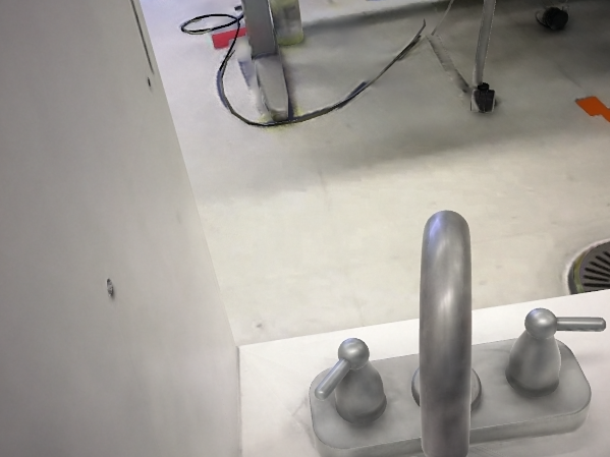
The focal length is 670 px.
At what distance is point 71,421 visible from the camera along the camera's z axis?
150mm

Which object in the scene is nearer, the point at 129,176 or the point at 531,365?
the point at 129,176

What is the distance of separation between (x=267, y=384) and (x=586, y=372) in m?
0.193

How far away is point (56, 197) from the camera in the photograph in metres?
0.161

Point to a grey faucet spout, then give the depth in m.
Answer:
(441, 349), 0.242 m

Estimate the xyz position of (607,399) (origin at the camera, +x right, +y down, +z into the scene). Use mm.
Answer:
(173, 98, 384)

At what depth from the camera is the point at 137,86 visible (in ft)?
0.884

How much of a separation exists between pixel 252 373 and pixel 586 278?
2.579ft

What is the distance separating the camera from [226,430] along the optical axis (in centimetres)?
35.9

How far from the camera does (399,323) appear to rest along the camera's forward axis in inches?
17.59

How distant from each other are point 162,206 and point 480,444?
0.222 m

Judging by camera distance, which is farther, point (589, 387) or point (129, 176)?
point (589, 387)

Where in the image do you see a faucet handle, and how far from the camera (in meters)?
(349, 370), 0.356 meters

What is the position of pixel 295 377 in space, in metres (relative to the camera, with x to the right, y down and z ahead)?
(-0.006, 0.094, 0.423)

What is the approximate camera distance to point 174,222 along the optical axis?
303mm

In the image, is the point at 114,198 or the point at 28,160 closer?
the point at 28,160

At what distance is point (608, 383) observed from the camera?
1.286 feet

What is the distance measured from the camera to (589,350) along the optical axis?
1.349ft

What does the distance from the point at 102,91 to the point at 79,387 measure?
0.330ft
